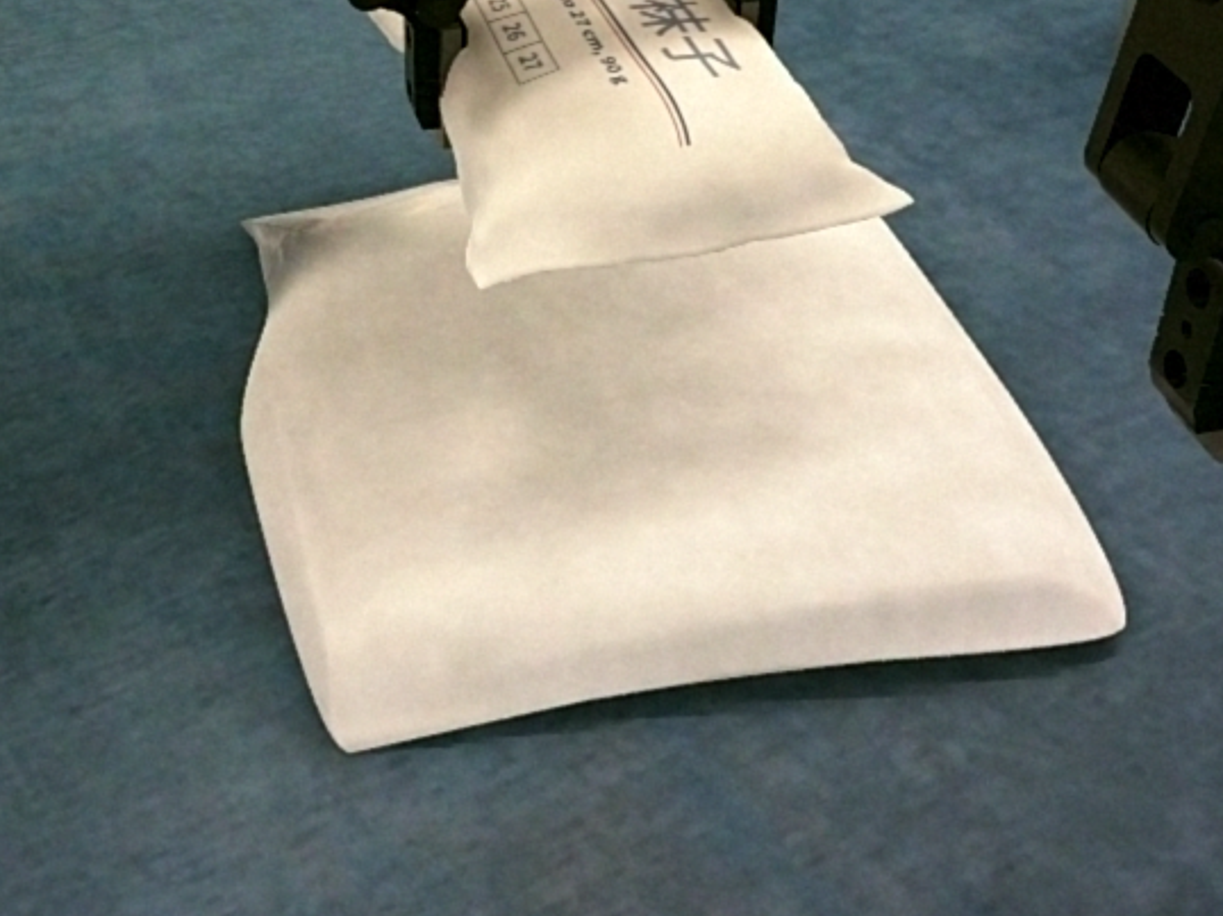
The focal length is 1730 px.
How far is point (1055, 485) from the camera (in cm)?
47.3
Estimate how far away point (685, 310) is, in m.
0.507
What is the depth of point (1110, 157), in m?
0.260
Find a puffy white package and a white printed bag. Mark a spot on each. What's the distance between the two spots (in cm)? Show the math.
Puffy white package: pixel (660, 514), depth ≈ 43.7 cm
White printed bag: pixel (637, 110), depth ≈ 42.3 cm
Offset across the image ≈ 10.0 cm
Depth offset = 43.7 − 42.3 = 1.4 cm
Distance = √(offset across the image² + depth offset²) = √(10.0² + 1.4²) = 10.1 cm
